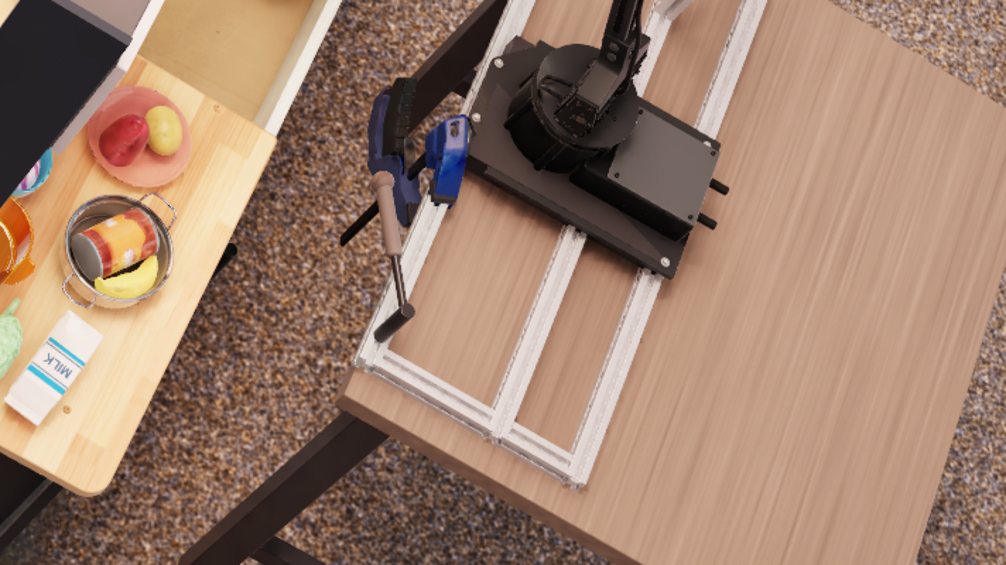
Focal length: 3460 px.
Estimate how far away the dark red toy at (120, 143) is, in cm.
309.6
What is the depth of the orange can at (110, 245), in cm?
294.3
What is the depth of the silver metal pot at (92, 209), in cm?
303.1
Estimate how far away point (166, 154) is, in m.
3.02
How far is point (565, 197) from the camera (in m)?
3.15
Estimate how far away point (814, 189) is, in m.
3.32
